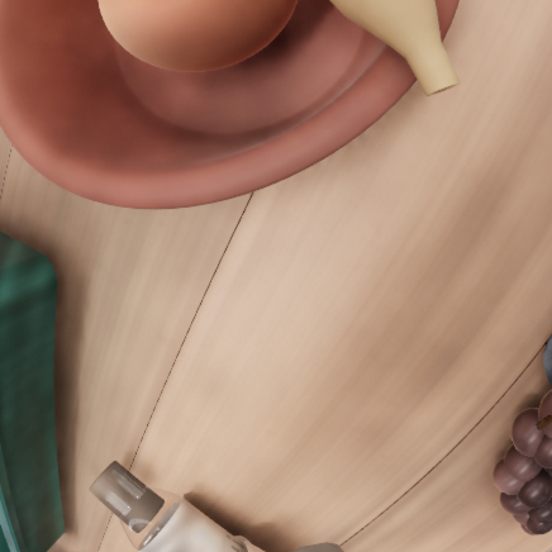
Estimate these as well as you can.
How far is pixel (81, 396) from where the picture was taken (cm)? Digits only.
21.9
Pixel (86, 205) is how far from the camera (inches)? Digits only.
7.1
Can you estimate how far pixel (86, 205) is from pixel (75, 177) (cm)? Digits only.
8.6
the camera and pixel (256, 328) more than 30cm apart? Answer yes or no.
no
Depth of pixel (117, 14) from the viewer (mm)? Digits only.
94
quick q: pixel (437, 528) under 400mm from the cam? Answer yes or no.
yes
